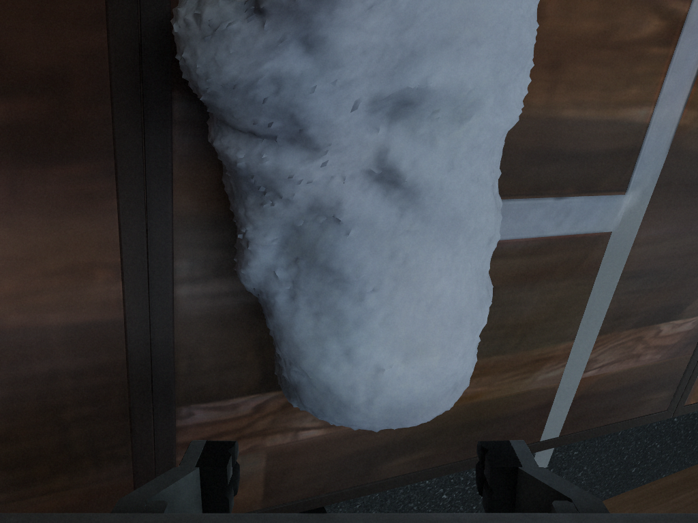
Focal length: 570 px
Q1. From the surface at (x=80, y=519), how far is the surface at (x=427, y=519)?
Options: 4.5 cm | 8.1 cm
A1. 8.1 cm

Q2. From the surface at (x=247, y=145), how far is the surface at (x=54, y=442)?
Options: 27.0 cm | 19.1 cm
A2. 19.1 cm

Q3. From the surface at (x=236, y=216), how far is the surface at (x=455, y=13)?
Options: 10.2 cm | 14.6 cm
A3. 10.2 cm

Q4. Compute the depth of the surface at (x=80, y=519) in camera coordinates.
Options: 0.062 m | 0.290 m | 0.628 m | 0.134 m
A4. 0.134 m

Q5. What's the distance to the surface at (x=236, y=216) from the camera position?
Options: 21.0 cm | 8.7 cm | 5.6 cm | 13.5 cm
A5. 21.0 cm

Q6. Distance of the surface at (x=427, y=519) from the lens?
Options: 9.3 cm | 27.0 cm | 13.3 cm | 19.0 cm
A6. 13.3 cm

